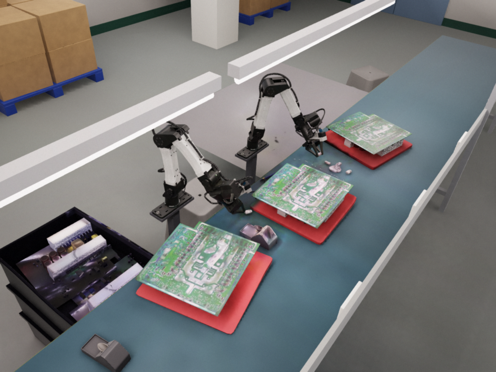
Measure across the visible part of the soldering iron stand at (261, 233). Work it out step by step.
Actual span ~ 16.2 cm
Opposite edges: (245, 225), (276, 242)
Span in pixels = sqrt((276 - 245)**2 + (242 - 225)**2) = 35 px
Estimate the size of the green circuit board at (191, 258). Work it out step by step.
Actual span ~ 34.3 cm
Opposite edges: (161, 245), (239, 280)
Span in pixels = sqrt((239 - 161)**2 + (280 - 245)**2) = 85 px
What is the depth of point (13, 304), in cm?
239.1
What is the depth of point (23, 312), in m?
2.107
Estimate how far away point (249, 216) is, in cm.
193.8
